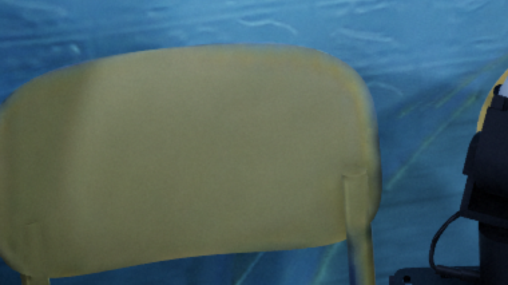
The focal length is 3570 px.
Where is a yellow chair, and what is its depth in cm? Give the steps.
Location: (205, 166)
Edges: (191, 45), (191, 256)
Size in the image = 256 - 45 = 211 px
Real size: about 19.2 cm
Distance from the camera = focal length * real size / size in the image = 3570 * 19.2 / 211 = 324.9 cm
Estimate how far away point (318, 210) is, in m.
3.21
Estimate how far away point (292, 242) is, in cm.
321.9
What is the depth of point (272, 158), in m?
3.21
